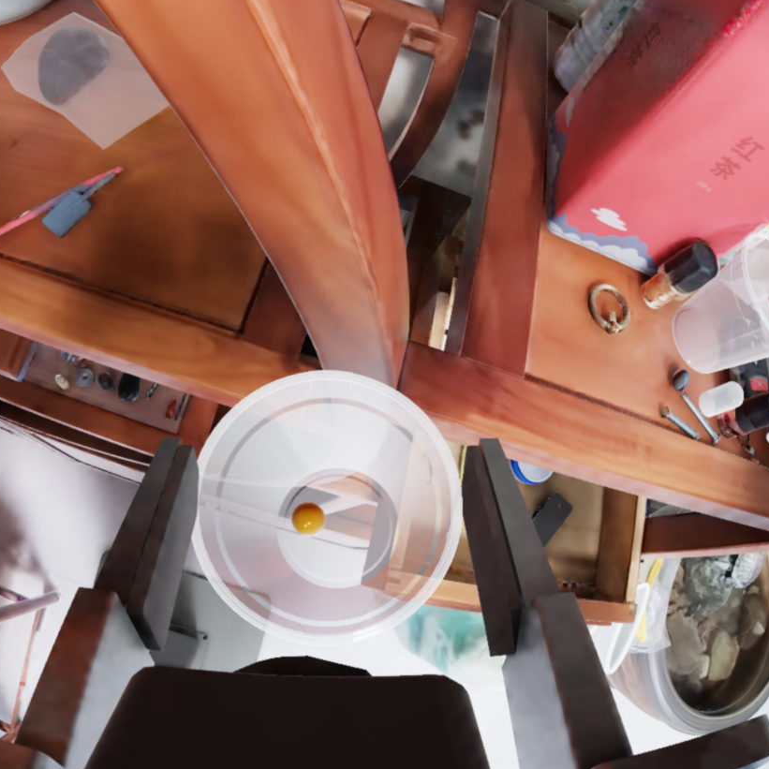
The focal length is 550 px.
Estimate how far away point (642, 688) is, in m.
0.930
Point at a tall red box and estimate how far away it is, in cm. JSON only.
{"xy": [688, 142], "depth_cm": 17.7}
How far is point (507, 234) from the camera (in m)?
0.244
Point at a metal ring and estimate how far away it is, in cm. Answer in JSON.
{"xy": [591, 303], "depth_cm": 24.5}
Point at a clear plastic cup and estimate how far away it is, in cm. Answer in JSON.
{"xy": [363, 562], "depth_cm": 16.9}
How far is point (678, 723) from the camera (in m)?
0.871
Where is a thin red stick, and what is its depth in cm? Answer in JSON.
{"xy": [24, 218], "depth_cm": 26.1}
